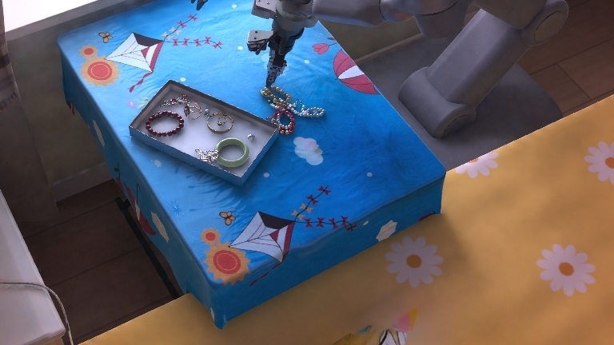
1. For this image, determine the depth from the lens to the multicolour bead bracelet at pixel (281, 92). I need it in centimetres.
~232 centimeters
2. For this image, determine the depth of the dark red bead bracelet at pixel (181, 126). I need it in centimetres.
~224 centimeters
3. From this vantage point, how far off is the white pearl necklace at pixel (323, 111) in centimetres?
~229 centimeters
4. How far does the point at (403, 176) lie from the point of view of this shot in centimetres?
~219 centimeters
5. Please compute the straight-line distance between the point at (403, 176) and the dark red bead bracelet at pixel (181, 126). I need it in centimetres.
~53 centimeters
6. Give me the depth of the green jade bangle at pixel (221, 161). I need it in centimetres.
~217 centimeters
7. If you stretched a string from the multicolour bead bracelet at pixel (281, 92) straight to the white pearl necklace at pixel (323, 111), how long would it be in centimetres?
~12 centimeters
